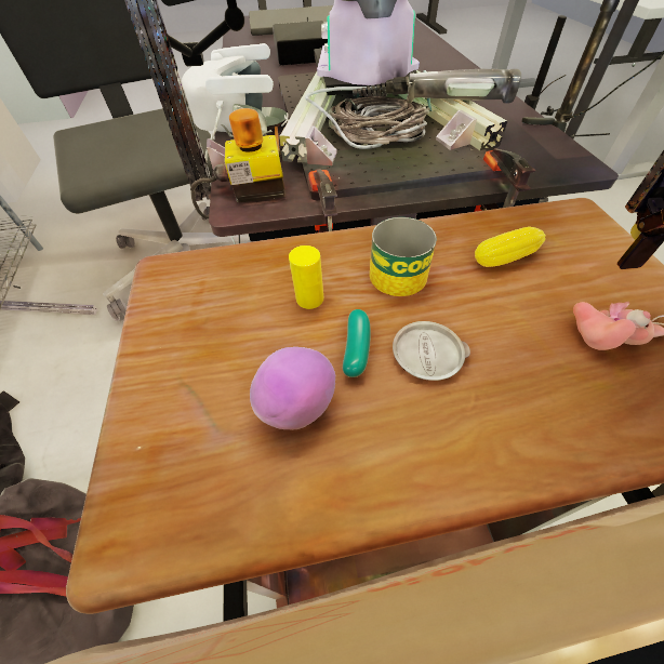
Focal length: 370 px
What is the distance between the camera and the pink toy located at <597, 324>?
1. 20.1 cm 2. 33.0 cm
2

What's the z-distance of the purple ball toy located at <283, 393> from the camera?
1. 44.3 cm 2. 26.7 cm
2

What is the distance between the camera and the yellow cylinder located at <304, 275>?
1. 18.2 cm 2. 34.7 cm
2

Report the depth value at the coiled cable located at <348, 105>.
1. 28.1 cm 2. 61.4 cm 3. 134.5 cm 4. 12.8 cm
2

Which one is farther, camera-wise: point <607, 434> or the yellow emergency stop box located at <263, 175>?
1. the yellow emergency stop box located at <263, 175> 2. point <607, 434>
1

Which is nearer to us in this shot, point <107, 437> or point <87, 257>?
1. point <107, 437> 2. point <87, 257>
1

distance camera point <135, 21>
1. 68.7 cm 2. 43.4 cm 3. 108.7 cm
2

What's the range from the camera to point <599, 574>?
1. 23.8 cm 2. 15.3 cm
2

